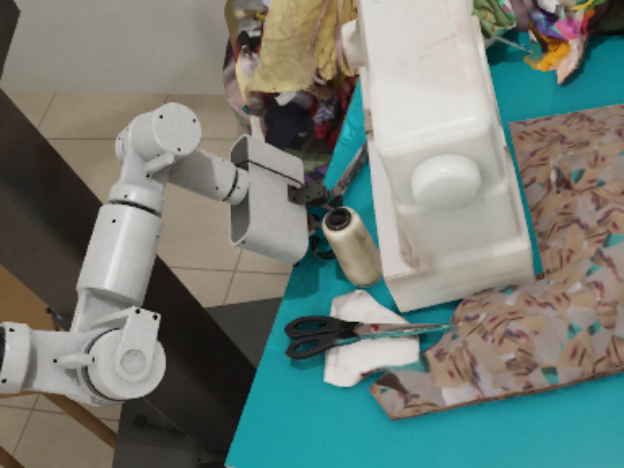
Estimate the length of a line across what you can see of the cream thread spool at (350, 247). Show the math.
True size ≈ 5.1 cm
Endpoints: (336, 255), (371, 237)
Size in pixels = √((371 − 336)² + (255 − 237)²) = 39 px
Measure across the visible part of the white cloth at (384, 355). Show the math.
True size ≈ 12.5 cm
Endpoints: (325, 371), (419, 347)
Size in pixels = √((419 − 325)² + (371 − 347)²) = 97 px
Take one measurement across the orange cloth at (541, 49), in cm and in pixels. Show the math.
True size ≈ 4.6 cm
Endpoints: (530, 66), (548, 39)
Size in pixels = √((548 − 530)² + (66 − 39)²) = 32 px
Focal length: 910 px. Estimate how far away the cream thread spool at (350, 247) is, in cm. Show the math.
Depth = focal length × true size ÷ size in pixels = 910 × 5.1 ÷ 39 = 119.0 cm
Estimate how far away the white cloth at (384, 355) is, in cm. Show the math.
Depth = focal length × true size ÷ size in pixels = 910 × 12.5 ÷ 97 = 117.3 cm
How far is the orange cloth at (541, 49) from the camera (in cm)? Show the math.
Depth = focal length × true size ÷ size in pixels = 910 × 4.6 ÷ 32 = 130.8 cm
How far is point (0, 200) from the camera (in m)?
1.137
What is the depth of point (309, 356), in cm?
114.6
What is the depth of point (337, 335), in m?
1.149
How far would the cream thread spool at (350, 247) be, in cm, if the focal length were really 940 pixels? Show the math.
Depth = focal length × true size ÷ size in pixels = 940 × 5.1 ÷ 39 = 122.9 cm
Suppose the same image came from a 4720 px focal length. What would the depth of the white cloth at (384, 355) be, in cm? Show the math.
Depth = focal length × true size ÷ size in pixels = 4720 × 12.5 ÷ 97 = 608.2 cm
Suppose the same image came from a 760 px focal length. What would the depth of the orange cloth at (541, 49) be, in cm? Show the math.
Depth = focal length × true size ÷ size in pixels = 760 × 4.6 ÷ 32 = 109.2 cm
